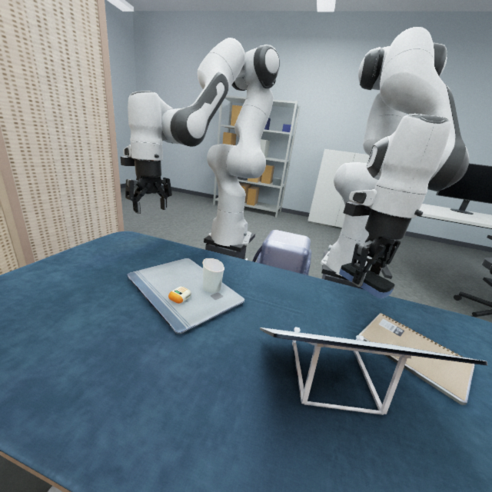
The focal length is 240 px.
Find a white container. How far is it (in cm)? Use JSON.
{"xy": [212, 267], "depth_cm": 71.0}
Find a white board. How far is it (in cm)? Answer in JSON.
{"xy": [417, 353], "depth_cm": 32.1}
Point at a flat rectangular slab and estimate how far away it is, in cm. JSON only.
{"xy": [175, 276], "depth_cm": 73.0}
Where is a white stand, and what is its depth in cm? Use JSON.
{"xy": [304, 395], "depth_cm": 41.5}
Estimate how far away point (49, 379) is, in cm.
41.0
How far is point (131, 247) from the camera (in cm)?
89.9
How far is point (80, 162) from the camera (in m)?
1.163
